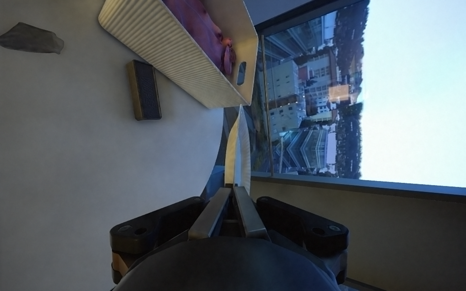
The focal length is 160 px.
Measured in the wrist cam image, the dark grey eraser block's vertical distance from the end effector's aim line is 16.1 cm up.
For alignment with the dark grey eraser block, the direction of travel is left.
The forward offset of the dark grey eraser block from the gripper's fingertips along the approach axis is 19.7 cm.
